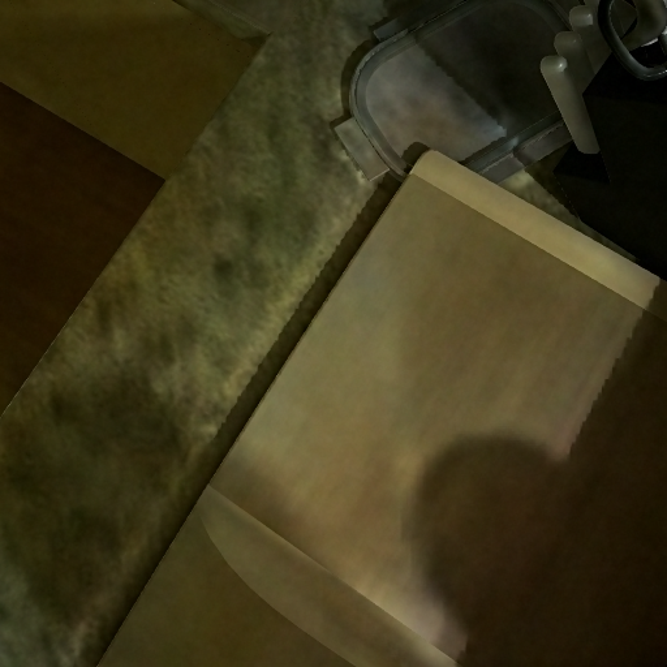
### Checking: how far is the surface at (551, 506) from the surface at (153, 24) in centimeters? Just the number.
64.0

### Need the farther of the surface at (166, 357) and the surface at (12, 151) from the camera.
surface at (12, 151)

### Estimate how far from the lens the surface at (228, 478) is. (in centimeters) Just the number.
51.1

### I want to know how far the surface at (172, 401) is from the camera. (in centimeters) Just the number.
53.7

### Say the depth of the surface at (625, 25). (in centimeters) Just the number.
51.0

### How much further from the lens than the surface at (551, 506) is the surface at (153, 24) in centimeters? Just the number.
27.2

